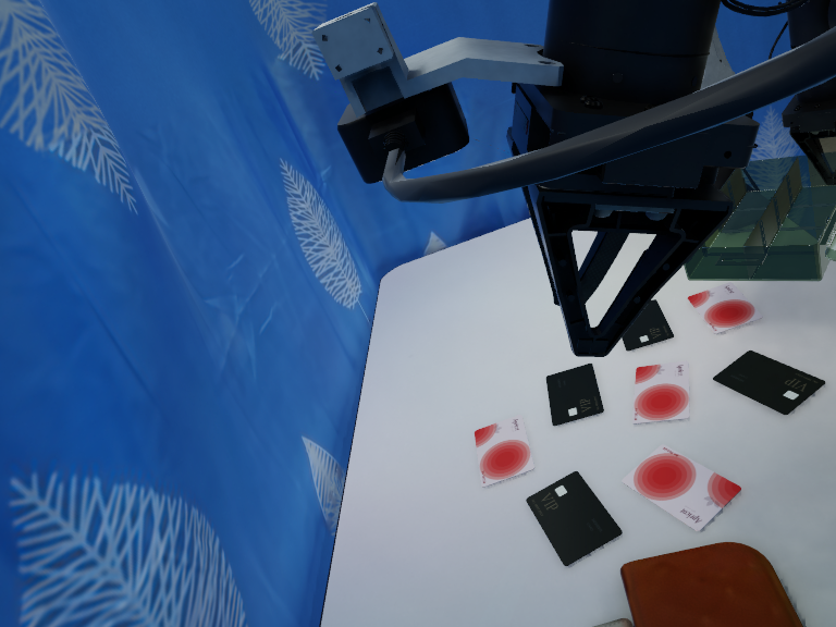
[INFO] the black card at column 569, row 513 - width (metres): 0.054
